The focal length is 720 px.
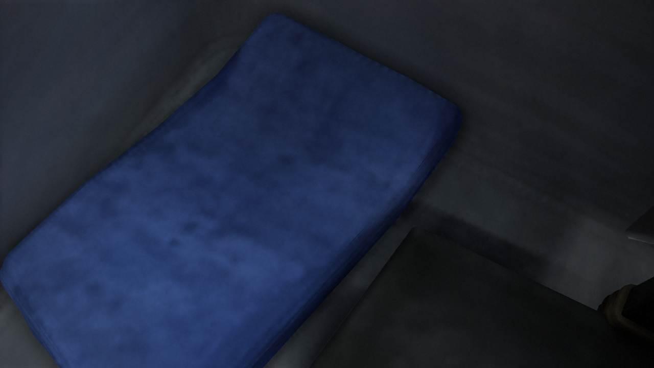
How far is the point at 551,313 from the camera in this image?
0.503ft

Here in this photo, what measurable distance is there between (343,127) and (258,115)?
21mm

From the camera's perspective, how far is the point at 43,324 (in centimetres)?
14.9

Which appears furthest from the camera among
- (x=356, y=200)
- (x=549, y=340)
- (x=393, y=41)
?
(x=393, y=41)

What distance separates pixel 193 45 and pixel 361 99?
5.5 cm

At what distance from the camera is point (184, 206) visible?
0.165 metres

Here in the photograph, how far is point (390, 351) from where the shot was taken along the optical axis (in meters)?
0.145

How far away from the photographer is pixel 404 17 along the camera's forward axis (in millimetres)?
184

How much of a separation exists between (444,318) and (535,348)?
0.065 feet

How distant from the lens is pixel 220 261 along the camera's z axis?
15.9cm

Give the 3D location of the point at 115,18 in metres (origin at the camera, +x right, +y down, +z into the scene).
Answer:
(-0.047, -0.037, 0.161)

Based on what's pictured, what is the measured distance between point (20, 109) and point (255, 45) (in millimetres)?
67

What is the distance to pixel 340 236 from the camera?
0.542 feet

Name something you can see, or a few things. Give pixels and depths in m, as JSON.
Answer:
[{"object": "blue slab", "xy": [257, 221], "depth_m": 0.165}]

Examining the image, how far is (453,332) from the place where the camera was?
0.148 metres

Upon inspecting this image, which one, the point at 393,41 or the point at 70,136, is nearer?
the point at 70,136

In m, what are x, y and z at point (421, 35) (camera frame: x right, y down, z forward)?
(0.024, -0.038, 0.186)

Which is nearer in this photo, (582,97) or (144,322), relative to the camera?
(144,322)
